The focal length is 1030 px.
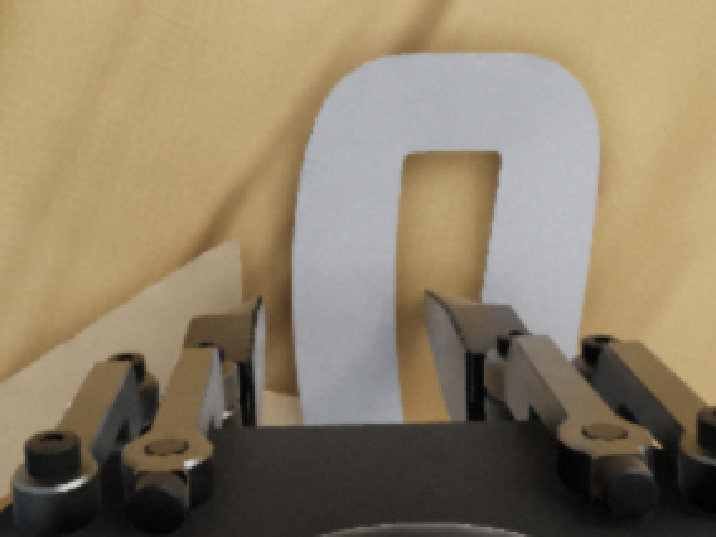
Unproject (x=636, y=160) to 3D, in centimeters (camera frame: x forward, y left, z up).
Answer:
(23.2, -6.1, 2.4)

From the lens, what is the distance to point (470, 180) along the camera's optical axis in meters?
0.232

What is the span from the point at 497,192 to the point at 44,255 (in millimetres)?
104

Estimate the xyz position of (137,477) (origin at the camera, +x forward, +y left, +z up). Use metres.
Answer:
(0.120, 0.025, -0.024)

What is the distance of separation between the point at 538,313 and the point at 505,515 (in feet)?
0.388

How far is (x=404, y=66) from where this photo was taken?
0.221 m

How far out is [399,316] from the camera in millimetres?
240

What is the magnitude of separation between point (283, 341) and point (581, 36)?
9.5 cm

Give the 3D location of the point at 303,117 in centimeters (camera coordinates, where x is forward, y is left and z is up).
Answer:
(22.8, 1.2, 3.4)

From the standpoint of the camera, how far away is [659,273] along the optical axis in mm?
239

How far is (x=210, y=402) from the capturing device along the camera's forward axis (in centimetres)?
14.7

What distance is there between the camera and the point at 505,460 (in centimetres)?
13.6

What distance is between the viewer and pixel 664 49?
22.6 centimetres

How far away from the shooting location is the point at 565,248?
0.767 feet

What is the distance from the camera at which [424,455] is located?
13.8 centimetres

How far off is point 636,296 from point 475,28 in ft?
0.231

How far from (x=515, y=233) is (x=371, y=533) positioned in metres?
0.145
